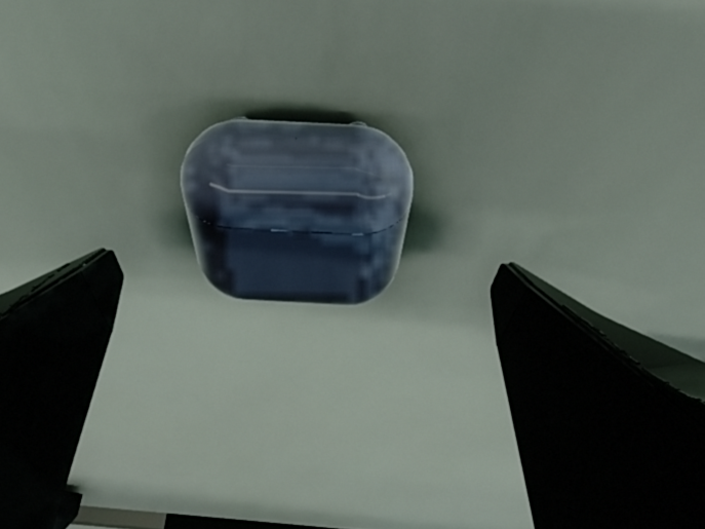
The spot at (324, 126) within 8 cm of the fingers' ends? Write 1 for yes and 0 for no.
1
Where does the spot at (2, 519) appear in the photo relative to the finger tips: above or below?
below
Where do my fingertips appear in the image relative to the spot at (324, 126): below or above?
below
